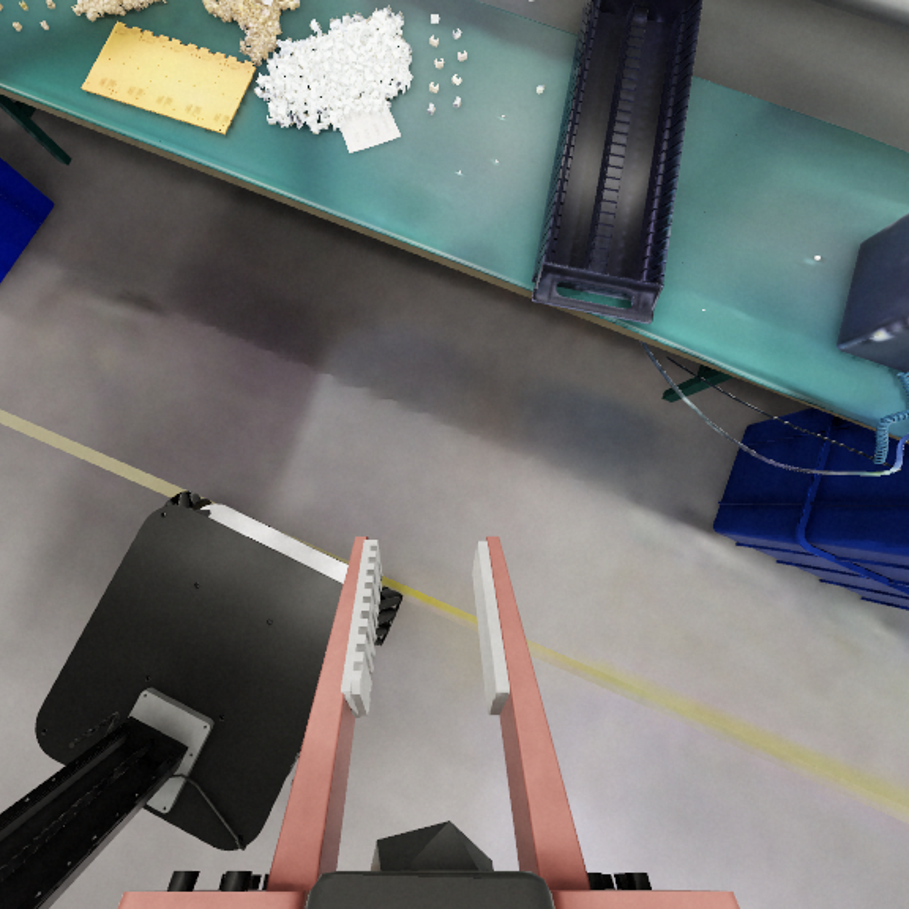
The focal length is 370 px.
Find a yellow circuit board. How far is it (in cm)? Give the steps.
Position in the image: (182, 78)
Edge pixels: (99, 55), (241, 99)
Span in pixels = √((241 - 99)² + (99 - 55)²) = 149 px
Physical span ≈ 20.3 cm
Depth = focal length · physical span / span in pixels = 370 · 20.3 / 149 = 50.4 cm
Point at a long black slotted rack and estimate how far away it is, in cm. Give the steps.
Position in the image: (630, 172)
Edge pixels: (557, 141), (680, 163)
Span in pixels = √((680 - 557)² + (163 - 141)²) = 125 px
Physical span ≈ 14.6 cm
Depth = focal length · physical span / span in pixels = 370 · 14.6 / 125 = 43.2 cm
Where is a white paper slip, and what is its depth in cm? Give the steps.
Position in the image: (355, 130)
Edge pixels: (342, 133), (392, 116)
Span in pixels = √((392 - 342)² + (133 - 116)²) = 53 px
Physical span ≈ 6.9 cm
Depth = focal length · physical span / span in pixels = 370 · 6.9 / 53 = 48.2 cm
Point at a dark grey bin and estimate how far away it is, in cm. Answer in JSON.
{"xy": [908, 338], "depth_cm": 38.6}
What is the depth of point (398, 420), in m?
1.203
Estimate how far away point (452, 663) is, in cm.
110.9
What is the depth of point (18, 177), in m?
1.184
